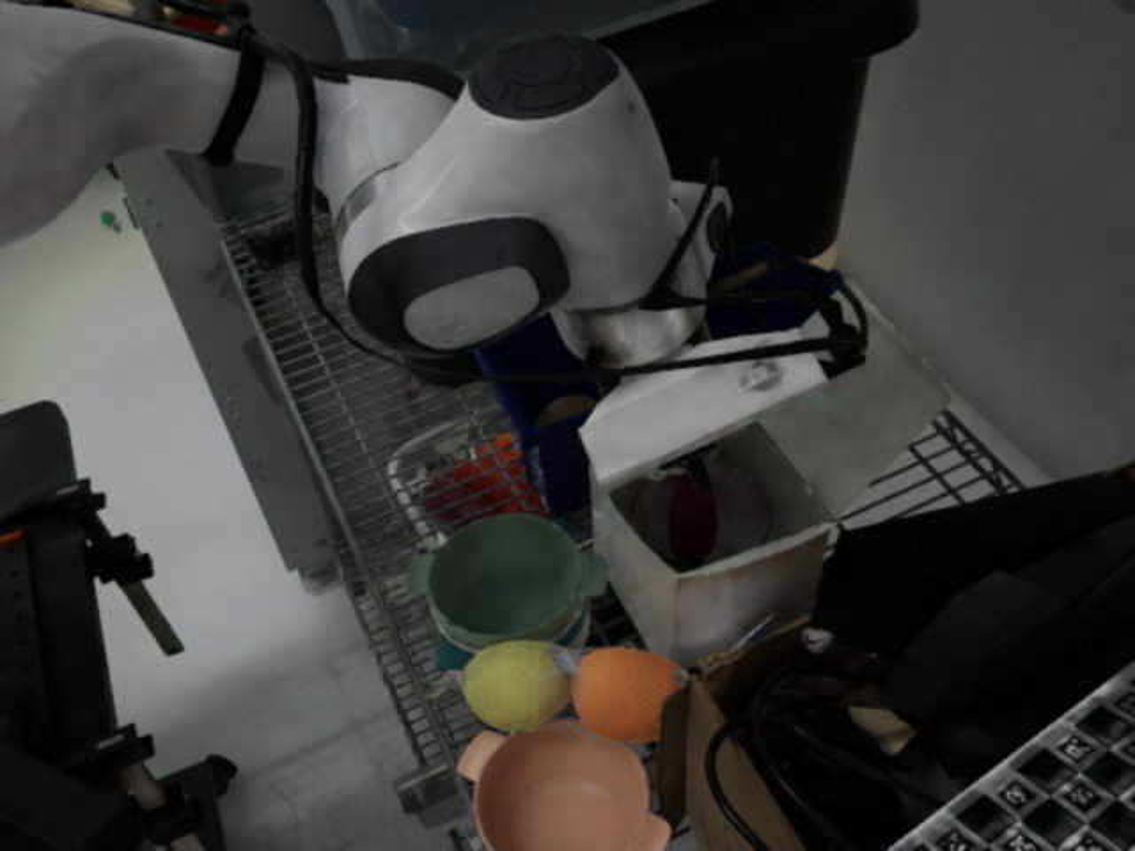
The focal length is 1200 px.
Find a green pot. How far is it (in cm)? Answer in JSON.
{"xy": [483, 571], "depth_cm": 97.5}
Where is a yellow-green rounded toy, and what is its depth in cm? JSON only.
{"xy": [500, 685], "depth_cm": 82.6}
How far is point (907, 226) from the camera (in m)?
2.05
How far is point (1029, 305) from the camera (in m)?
1.84
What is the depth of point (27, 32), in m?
0.51
